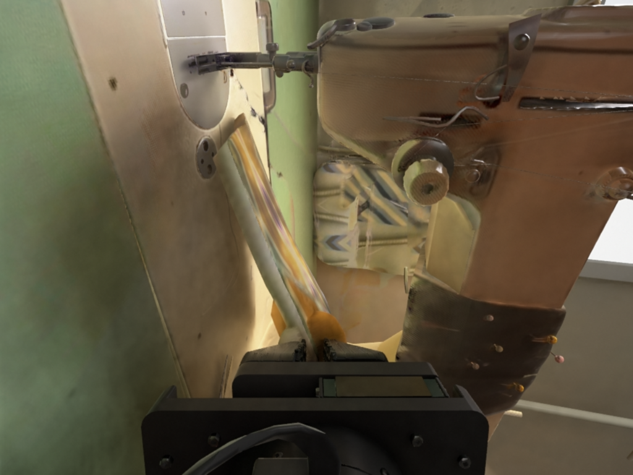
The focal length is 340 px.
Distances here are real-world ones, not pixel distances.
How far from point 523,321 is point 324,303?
11.4 centimetres

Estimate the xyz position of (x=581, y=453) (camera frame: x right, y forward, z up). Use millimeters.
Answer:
(610, 786, -498)

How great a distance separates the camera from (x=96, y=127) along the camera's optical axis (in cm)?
12.2

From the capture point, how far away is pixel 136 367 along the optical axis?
160mm

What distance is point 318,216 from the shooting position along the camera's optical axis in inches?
21.97

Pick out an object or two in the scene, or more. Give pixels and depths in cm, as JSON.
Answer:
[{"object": "long narrow strip", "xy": [251, 205], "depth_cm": 15.2}, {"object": "sewing machine tension knob", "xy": [425, 175], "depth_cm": 13.4}]

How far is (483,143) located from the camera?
0.15 metres

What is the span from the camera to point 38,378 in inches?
4.39

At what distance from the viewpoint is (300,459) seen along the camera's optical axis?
7.9 cm

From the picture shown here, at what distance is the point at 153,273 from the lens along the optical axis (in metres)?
0.17

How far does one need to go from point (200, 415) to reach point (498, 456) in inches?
40.75

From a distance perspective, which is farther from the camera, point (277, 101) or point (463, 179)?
point (277, 101)

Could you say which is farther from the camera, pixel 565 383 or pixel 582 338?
pixel 565 383

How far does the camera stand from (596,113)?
0.13m

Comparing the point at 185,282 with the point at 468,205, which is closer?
the point at 468,205

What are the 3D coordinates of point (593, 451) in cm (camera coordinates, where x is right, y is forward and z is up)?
(62.8, 77.2, -48.4)

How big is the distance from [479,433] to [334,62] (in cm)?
16.0

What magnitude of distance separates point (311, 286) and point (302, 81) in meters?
0.29
